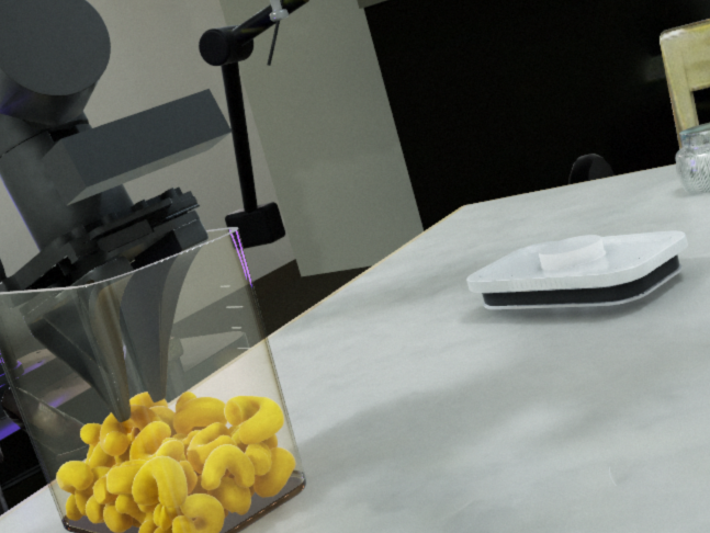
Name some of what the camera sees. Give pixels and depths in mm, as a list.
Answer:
- clear container (145, 471): 528 mm
- white rectangular container lid (588, 264): 786 mm

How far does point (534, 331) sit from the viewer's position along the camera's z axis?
29.96 inches

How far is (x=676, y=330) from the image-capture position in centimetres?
67.7

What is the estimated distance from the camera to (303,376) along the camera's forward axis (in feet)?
2.674

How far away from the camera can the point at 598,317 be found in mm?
752

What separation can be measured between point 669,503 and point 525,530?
0.064m

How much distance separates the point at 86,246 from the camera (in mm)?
529

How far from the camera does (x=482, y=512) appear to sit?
19.65 inches

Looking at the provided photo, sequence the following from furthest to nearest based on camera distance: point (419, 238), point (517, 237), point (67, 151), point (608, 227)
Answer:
point (419, 238), point (517, 237), point (608, 227), point (67, 151)

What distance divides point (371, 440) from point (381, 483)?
0.070 metres

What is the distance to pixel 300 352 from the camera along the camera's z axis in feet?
2.922

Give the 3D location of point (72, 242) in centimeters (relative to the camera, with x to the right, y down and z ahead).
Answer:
(-14.1, -1.2, 52.5)

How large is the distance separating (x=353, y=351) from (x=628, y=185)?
523 millimetres

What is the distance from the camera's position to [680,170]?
42.49 inches

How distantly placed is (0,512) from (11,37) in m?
0.471

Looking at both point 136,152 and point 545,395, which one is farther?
point 545,395

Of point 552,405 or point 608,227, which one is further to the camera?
point 608,227

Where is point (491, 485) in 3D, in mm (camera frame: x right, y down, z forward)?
(68, 110, 526)
